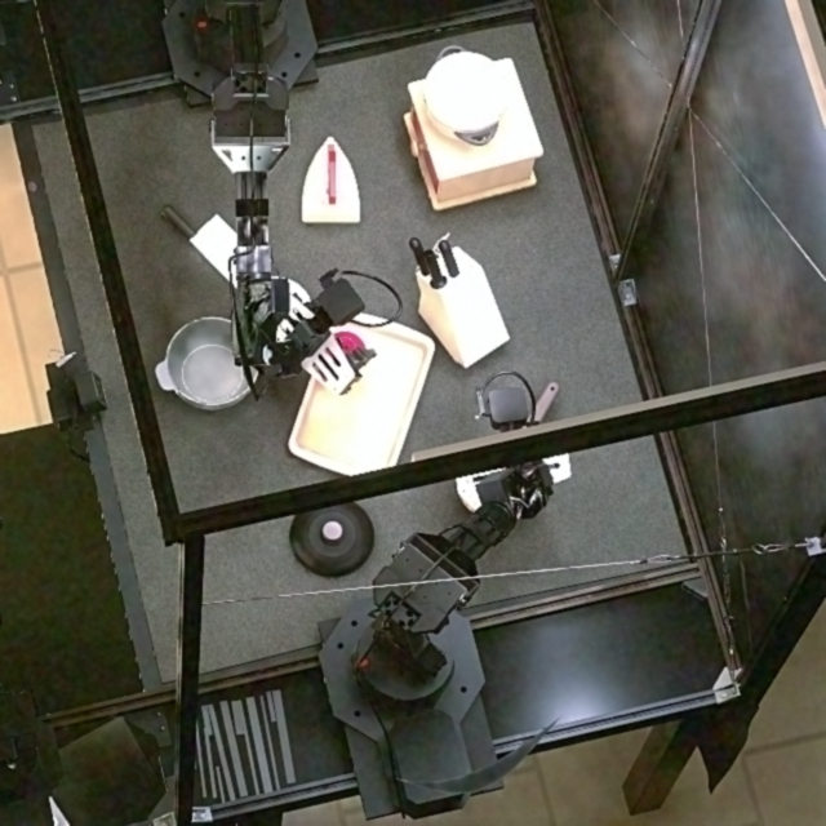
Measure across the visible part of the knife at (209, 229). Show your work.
True size ≈ 5.4 cm
Opposite edges: (194, 245), (221, 218)
Apparent size = sqrt((221 - 194)^2 + (245 - 218)^2) = 38 px
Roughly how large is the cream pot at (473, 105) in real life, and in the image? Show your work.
True size ≈ 11.9 cm
Opposite edges: (447, 135), (483, 55)
Apparent size = sqrt((483 - 447)^2 + (135 - 55)^2) = 88 px
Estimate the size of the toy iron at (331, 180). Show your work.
True size ≈ 12.4 cm
Opposite edges: (331, 136), (331, 224)
Apparent size = 224 - 136 = 88 px
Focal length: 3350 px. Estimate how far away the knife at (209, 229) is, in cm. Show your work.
Distance = focal length * true size / apparent size = 3350 * 5.4 / 38 = 476.1 cm
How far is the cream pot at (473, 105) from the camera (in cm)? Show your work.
Distance = focal length * true size / apparent size = 3350 * 11.9 / 88 = 453.0 cm
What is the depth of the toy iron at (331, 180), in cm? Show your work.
Distance = focal length * true size / apparent size = 3350 * 12.4 / 88 = 472.0 cm
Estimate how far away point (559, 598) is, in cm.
443.3
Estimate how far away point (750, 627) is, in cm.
432.3
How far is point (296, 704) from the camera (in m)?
4.39
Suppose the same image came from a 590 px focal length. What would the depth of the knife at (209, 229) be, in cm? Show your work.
Distance = focal length * true size / apparent size = 590 * 5.4 / 38 = 83.8 cm
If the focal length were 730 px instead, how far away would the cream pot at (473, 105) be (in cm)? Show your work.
Distance = focal length * true size / apparent size = 730 * 11.9 / 88 = 98.7 cm
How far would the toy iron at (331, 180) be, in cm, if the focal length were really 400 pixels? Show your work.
Distance = focal length * true size / apparent size = 400 * 12.4 / 88 = 56.4 cm
